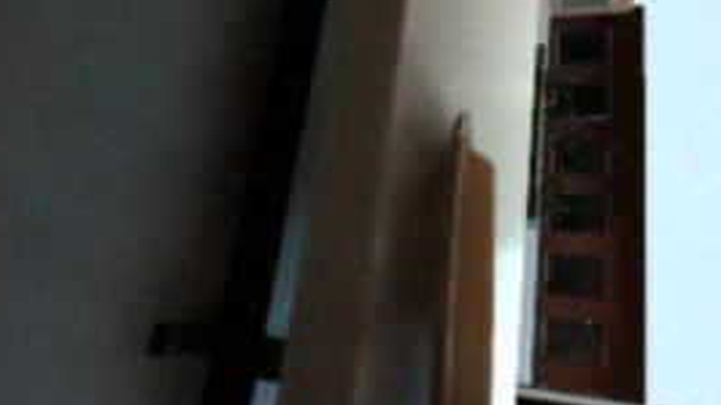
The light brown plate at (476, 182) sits 18.0 centimeters from the camera.
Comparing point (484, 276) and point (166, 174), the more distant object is point (166, 174).
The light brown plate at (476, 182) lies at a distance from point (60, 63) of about 88.4 centimeters.
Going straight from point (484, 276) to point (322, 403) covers 7.4 centimeters.
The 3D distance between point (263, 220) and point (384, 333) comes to 106.7 centimeters.
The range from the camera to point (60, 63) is 84.8 centimeters.
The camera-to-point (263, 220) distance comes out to 122.5 centimeters.
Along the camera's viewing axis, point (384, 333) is 18.7 centimeters out.
